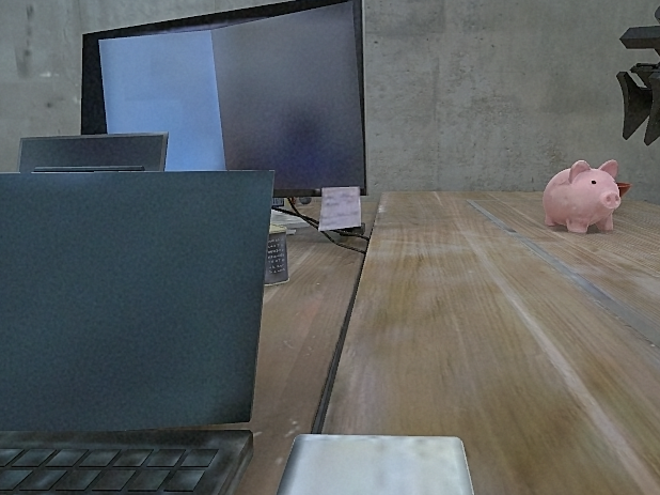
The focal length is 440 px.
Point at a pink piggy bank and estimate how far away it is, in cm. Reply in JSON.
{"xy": [594, 203], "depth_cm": 77.9}
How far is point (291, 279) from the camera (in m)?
0.675
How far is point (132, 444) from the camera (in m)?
0.280
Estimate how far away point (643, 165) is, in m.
1.438
